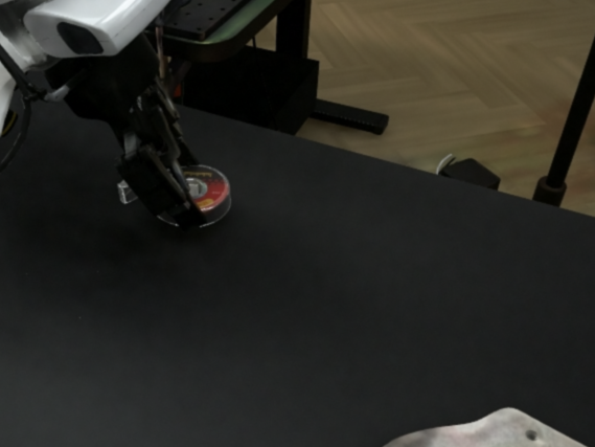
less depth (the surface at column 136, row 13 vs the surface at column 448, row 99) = The surface at column 136, row 13.
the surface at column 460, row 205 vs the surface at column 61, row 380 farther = The surface at column 460, row 205.
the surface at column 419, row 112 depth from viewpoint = 226 cm.
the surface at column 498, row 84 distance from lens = 241 cm.
